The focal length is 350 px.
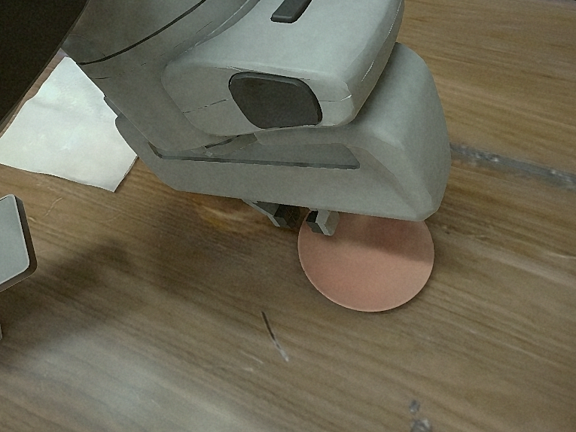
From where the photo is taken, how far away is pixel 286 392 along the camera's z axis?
0.752 feet

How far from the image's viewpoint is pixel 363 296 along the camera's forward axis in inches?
9.78

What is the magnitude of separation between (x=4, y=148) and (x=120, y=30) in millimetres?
318

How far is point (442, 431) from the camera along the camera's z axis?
8.43 inches

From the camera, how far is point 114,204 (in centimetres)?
30.6

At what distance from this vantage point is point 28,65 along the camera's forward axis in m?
0.088

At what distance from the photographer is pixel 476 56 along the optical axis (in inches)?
14.33

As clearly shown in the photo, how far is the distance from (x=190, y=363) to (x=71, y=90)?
1.029 ft

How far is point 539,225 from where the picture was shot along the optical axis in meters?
0.273

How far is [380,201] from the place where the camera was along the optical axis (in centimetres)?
16.9

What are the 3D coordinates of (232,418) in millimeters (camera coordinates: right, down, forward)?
(-35, 128, 224)

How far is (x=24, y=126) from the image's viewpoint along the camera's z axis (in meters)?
0.354

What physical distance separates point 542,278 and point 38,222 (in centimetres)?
39.9

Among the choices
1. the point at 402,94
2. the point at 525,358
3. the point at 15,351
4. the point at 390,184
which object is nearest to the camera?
the point at 402,94

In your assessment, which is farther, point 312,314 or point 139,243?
point 139,243

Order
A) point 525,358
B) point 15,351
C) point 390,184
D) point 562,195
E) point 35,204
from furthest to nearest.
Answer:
point 35,204
point 562,195
point 15,351
point 525,358
point 390,184

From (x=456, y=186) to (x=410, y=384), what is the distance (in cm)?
16.0

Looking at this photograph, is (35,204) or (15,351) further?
(35,204)

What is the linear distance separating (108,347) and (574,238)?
351mm

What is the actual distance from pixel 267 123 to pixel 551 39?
400 mm

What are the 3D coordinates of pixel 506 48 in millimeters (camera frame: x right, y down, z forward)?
(227, -174, 367)

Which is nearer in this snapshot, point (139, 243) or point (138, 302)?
point (138, 302)

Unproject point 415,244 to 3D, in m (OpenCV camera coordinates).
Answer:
(0.095, 0.022, 0.265)
